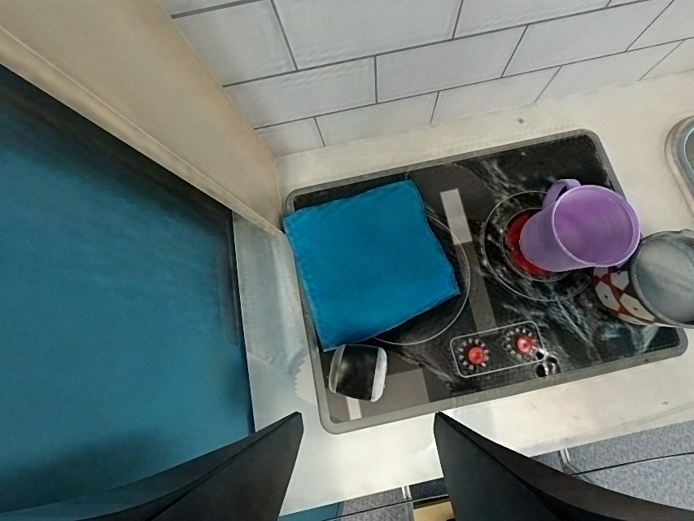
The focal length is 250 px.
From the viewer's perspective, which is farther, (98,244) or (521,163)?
(521,163)

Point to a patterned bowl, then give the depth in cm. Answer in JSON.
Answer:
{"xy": [621, 299], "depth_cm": 14.6}

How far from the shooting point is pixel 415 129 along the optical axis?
217 millimetres

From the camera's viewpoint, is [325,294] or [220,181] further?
[325,294]

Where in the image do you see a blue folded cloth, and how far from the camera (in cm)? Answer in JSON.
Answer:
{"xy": [356, 278], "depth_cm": 18.7}

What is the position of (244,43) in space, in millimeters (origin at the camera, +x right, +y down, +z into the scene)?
(-52, -115, 139)

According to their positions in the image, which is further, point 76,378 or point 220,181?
point 220,181

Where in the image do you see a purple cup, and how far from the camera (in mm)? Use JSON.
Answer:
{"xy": [603, 238], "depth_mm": 144}

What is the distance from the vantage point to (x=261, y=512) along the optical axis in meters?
0.075

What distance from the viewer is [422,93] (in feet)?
0.597

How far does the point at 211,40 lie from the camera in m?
0.137

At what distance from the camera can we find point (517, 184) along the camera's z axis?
0.190 m

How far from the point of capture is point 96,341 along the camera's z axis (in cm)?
11.5

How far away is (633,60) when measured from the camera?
172 millimetres

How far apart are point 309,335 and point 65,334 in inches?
4.76

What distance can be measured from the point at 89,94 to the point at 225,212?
155mm

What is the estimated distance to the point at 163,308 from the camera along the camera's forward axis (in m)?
0.149

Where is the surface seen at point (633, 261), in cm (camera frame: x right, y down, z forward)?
(18.7, 0.1, 13.7)

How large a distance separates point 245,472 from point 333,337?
0.394 ft

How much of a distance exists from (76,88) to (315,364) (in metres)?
0.176
